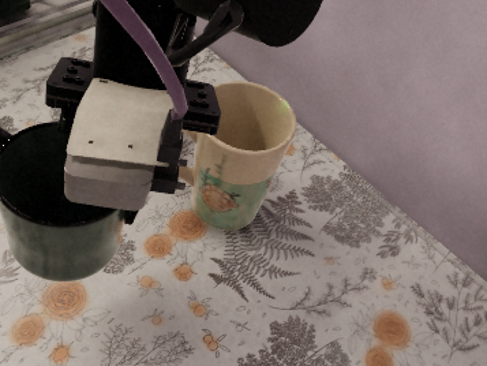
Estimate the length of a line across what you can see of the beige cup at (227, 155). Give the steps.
Real size ≈ 15.1 cm
Opposite edges: (197, 215), (262, 86)
Size in pixels = √((262 - 197)² + (215 - 86)²) = 144 px
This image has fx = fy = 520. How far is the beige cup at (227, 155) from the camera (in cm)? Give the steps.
Distance from the camera = focal length × real size / size in pixels = 520 × 15.1 / 144 = 54.5 cm
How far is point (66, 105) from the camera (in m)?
0.303
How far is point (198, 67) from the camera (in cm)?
70.5
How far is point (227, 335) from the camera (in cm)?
49.5
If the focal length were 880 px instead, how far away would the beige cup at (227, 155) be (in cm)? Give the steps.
Distance from the camera = focal length × real size / size in pixels = 880 × 15.1 / 144 = 92.3 cm
